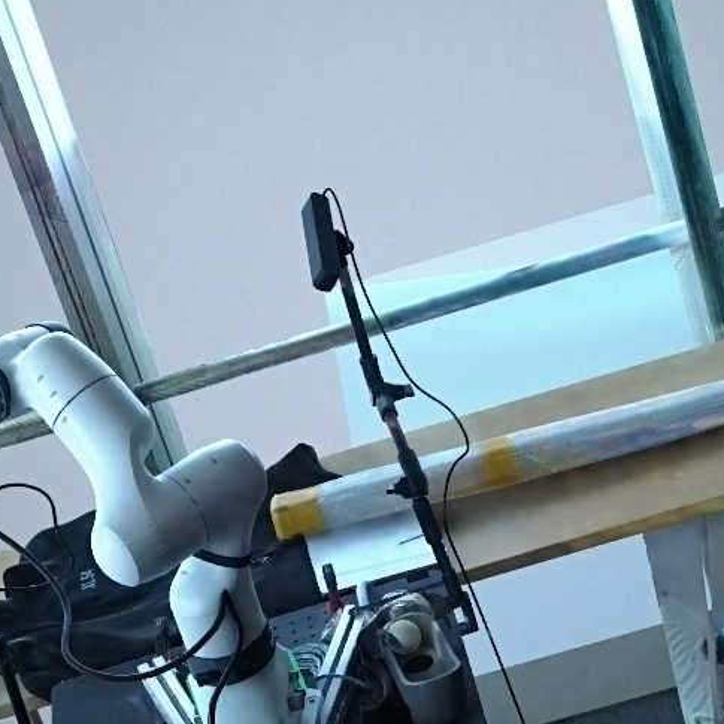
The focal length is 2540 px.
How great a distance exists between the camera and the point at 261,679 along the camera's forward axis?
333.1 centimetres

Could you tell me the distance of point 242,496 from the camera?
10.757 feet

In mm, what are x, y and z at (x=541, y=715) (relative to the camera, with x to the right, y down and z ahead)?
(324, 639, 4603)

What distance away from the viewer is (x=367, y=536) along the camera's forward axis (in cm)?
393.0

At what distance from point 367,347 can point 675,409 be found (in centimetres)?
56.1

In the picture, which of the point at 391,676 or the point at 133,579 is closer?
the point at 133,579

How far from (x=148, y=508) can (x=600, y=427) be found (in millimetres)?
962

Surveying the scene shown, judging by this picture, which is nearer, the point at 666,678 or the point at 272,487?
the point at 272,487

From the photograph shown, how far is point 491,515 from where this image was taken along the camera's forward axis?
12.877ft

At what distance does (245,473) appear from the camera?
10.774 ft

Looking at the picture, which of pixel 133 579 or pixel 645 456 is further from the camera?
pixel 645 456

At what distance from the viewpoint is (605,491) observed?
3895 millimetres

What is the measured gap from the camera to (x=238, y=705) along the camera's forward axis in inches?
130.49

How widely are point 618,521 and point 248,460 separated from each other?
0.751 metres

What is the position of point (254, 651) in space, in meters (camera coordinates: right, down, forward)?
(-0.140, 0.378, 3.331)

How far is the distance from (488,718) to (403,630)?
1188 mm

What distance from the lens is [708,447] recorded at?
3925mm
